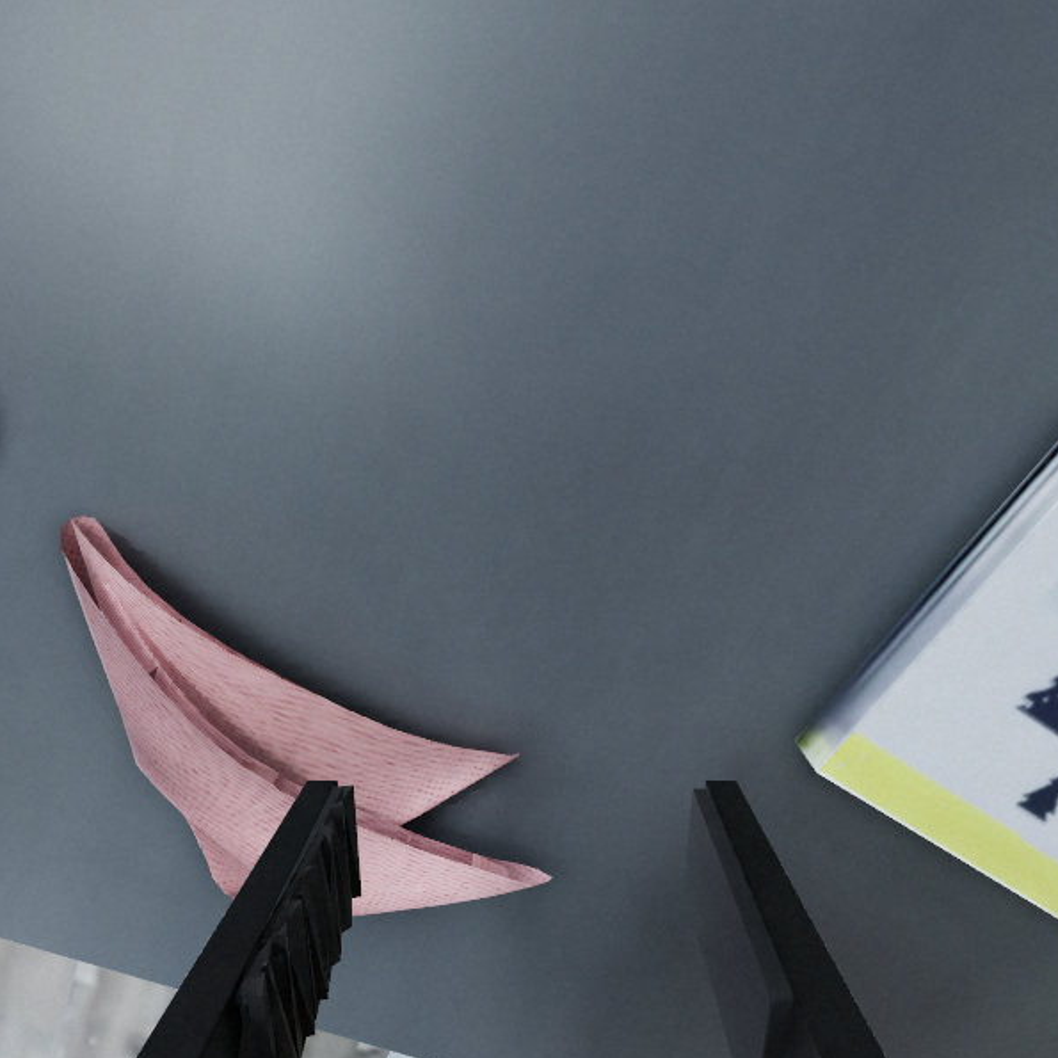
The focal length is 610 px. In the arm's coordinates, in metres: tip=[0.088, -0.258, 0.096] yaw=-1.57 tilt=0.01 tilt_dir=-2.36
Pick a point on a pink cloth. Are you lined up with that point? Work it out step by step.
Pink cloth: pixel (228, 769)
Where the gripper would land: (525, 655)
Gap right in the image ≈ -0.095 m
Gap up in the image ≈ -0.025 m
Image right, in the arm's axes = (cos(yaw), sin(yaw)) = (cos(-1.57), sin(-1.57)) = (0.001, -1.000)
Image up, in the arm's axes = (-sin(yaw), cos(yaw)) = (1.000, 0.001)
Move = gap right * image right + gap up * image up = -0.095 * (0.001, -1.000) + (-0.025) * (1.000, 0.001) = (-0.025, 0.095) m
Target = tip + move = (0.088, -0.258) + (-0.025, 0.095) = (0.063, -0.163) m
Distance to move = sqrt((-0.025)^2 + 0.095^2) = 0.098 m
Lined up (within 0.02 m)? 0.098 >= 0.02, so no
